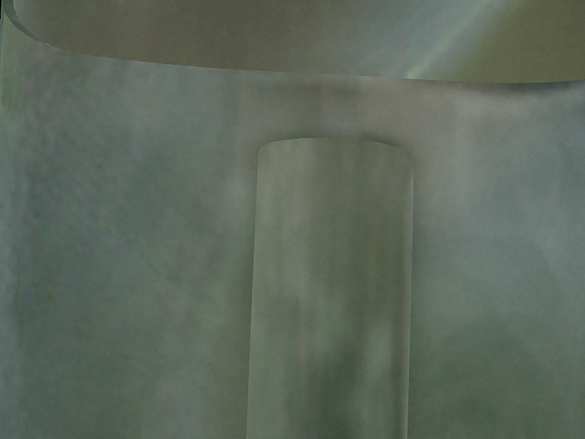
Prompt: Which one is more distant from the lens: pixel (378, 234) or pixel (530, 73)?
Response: pixel (530, 73)

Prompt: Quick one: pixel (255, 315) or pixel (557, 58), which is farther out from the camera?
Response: pixel (557, 58)

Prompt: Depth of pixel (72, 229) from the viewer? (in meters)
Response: 0.111 m

